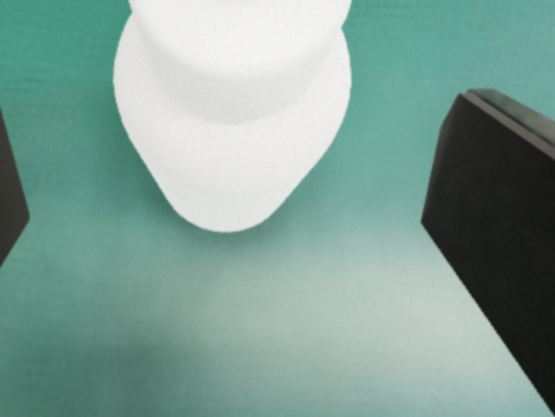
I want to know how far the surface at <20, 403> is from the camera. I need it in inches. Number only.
4.4

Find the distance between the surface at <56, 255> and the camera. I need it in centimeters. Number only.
11.9

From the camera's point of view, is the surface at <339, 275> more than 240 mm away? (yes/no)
No

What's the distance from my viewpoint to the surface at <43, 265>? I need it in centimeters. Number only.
11.8

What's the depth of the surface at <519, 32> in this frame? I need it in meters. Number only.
0.150

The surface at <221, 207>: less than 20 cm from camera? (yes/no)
Yes

